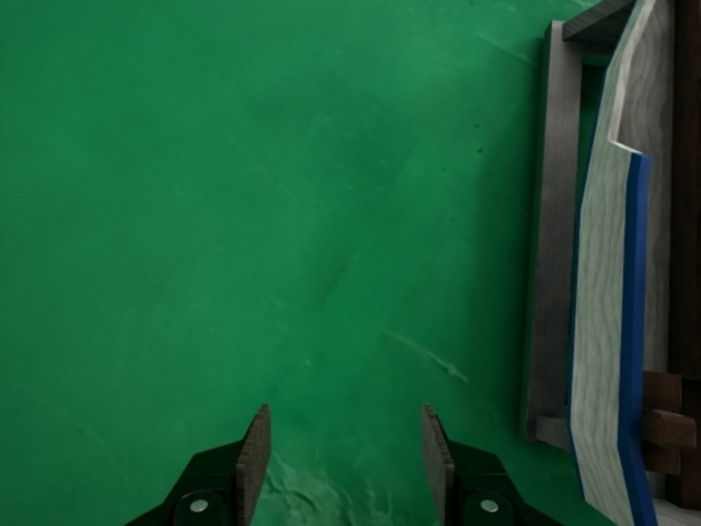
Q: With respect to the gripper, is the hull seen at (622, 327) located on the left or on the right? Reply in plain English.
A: Going by the photo, right.
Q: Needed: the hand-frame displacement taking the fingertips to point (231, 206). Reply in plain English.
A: Head 0.073 meters left, 0.071 meters up and 0.141 meters forward.
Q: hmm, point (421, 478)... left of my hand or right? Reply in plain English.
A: Pretty sure it's right.
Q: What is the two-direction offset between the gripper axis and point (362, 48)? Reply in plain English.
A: 0.009 meters right and 0.172 meters up.
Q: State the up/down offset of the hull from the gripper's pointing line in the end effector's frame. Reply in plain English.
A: Looks like 0.032 meters up.
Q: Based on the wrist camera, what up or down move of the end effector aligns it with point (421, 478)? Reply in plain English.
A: A correction of 0.081 meters down.
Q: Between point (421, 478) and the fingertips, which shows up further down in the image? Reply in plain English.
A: Point (421, 478) is further down in the image.
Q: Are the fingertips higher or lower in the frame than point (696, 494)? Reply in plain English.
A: In the frame, the fingertips appear higher than point (696, 494).
